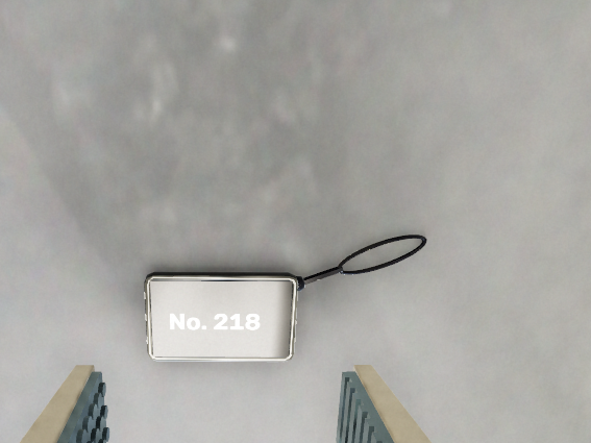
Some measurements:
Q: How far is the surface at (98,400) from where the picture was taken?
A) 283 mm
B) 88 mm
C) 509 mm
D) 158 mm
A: B
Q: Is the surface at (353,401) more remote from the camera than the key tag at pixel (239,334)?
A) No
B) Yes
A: A
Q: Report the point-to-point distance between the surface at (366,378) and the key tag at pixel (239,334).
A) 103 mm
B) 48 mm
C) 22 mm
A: B
